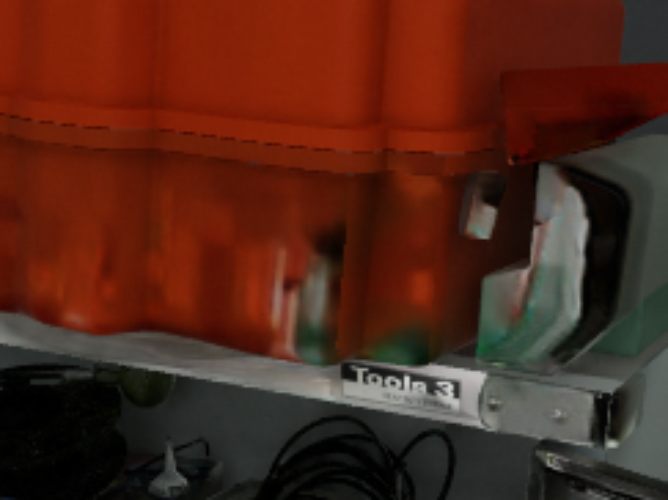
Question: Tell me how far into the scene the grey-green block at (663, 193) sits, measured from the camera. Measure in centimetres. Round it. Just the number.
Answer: 101

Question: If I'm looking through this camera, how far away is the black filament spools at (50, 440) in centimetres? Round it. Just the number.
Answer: 146

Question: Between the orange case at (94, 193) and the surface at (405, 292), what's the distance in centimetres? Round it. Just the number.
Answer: 21

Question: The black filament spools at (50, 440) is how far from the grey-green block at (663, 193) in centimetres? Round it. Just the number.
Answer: 70

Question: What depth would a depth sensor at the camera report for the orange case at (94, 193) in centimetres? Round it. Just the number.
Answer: 96

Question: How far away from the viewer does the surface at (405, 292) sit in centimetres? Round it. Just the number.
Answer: 93

